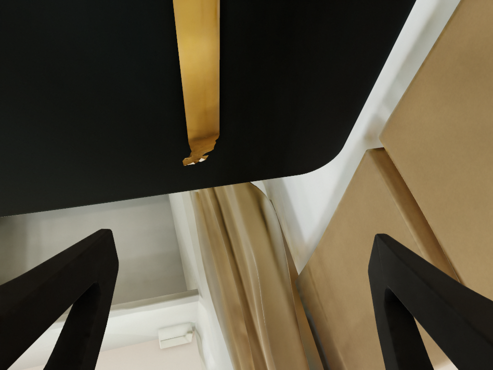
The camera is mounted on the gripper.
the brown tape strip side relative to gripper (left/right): Left
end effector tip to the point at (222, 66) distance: 41.0 cm
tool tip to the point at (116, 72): 40.0 cm
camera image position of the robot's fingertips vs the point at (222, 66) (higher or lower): Lower
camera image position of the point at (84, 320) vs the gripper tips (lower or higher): Lower
